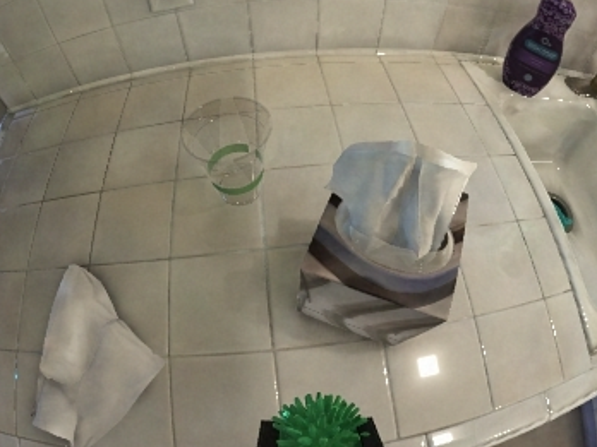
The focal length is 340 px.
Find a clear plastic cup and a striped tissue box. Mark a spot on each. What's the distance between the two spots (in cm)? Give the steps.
Clear plastic cup: pixel (222, 129), depth ~ 37.5 cm
Striped tissue box: pixel (397, 298), depth ~ 22.3 cm
Offset across the image ~ 22.1 cm
Depth offset = 37.5 - 22.3 = 15.2 cm
Distance = sqrt(offset across the image**2 + depth offset**2) = sqrt(22.1**2 + 15.2**2) = 26.8 cm
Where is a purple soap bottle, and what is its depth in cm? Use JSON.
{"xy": [524, 60], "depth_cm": 47.0}
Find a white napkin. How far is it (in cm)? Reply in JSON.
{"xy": [100, 370], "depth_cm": 30.7}
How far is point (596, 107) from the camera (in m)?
0.546
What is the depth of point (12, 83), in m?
0.464
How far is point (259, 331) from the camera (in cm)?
33.9
